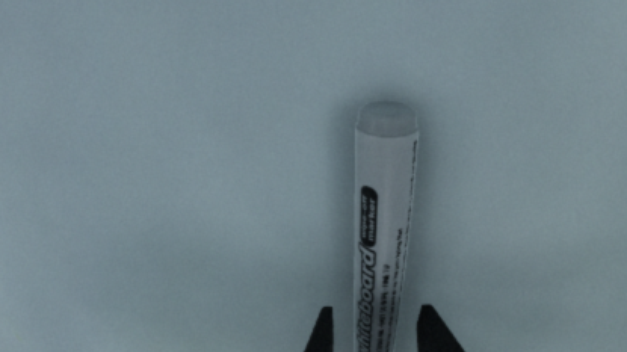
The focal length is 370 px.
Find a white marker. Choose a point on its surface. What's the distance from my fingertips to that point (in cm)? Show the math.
Where the fingertips would meet: at (376, 315), depth ≈ 11.8 cm
White marker: at (373, 237), depth ≈ 10.1 cm
Forward = object depth - fingertip depth = 10.1 - 11.8 = -1.7 cm
Right of the fingertips ≈ -0.3 cm
Down from the fingertips ≈ -3.0 cm
Straight-line distance = √(forward² + right² + down²) = √((-1.7)² + (-0.3)² + (-3.0)²) = 3.5 cm
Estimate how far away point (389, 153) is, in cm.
8.8
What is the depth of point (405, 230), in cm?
10.2
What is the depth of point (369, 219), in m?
0.10
